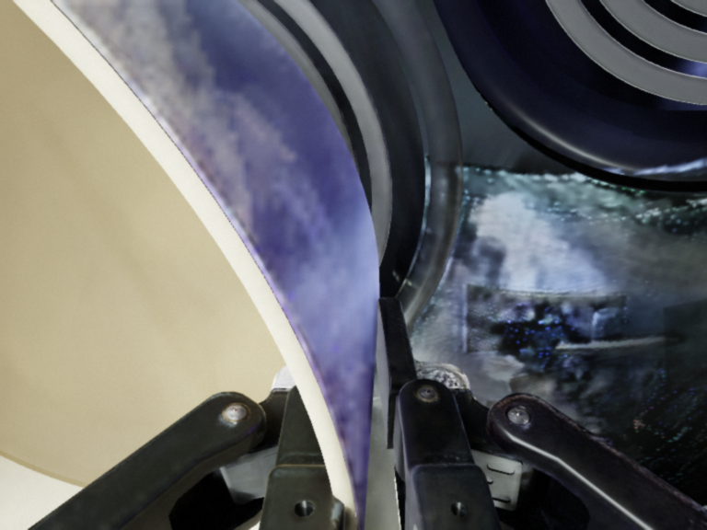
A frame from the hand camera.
Camera-to-spot at (x=110, y=492) range?
A) 9 mm
B) 85 mm
C) 19 mm
D) 40 mm
=> B)
Depth of the spot at (x=334, y=417) from the viewer?
A) 73 mm
B) 105 mm
=> A)
How far does the spot at (x=337, y=479) lie from the point of view of this shot?
A) 40 mm
B) 20 mm
C) 149 mm
D) 77 mm
=> D)
Depth to the spot at (x=383, y=351), please.
A) 73 mm
B) 130 mm
C) 40 mm
D) 235 mm
=> B)
What is the depth value of the spot at (x=553, y=313)?
A) 385 mm
B) 215 mm
=> B)
